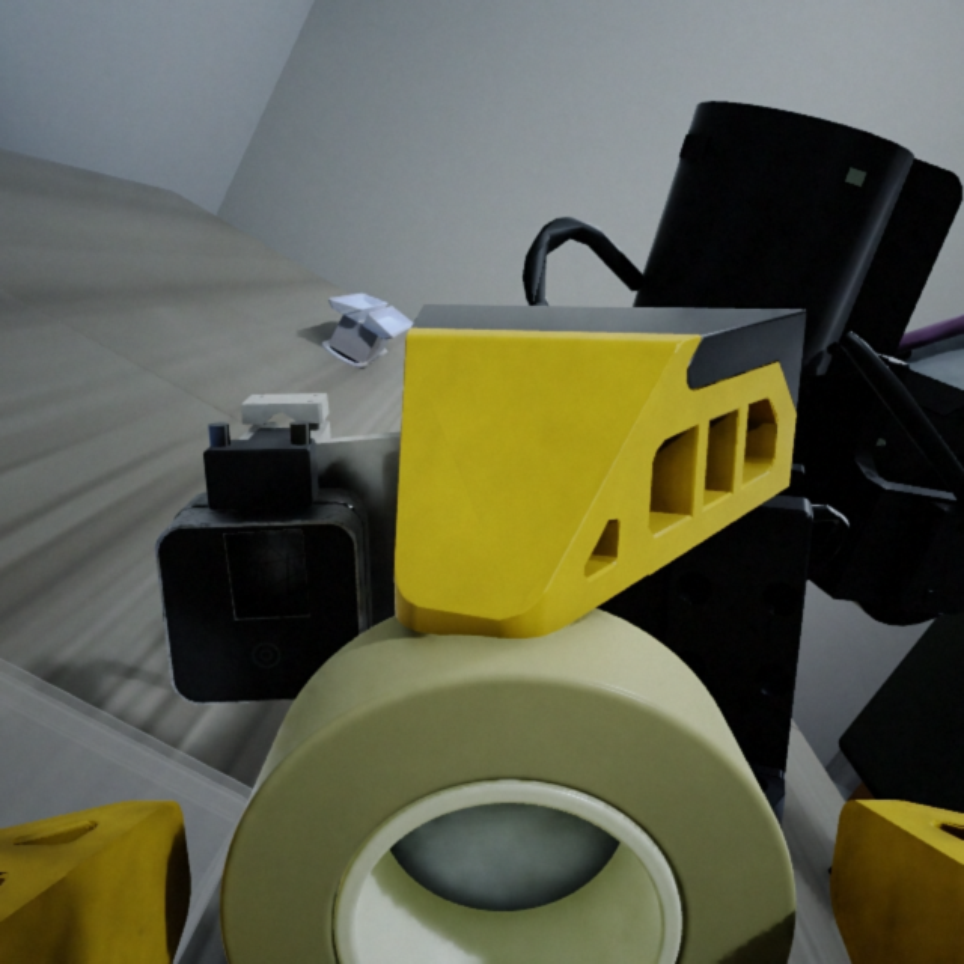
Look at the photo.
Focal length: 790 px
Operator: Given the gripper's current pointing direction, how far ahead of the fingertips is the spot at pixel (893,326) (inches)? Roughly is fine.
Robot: Approx. 6 in.
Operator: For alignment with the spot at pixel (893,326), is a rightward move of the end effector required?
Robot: Yes.
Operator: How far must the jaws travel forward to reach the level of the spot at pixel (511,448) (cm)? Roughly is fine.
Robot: Approx. 1 cm.
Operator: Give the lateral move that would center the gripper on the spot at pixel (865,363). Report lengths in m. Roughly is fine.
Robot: Right by 0.09 m.
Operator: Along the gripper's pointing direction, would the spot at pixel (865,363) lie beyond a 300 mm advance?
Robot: No.
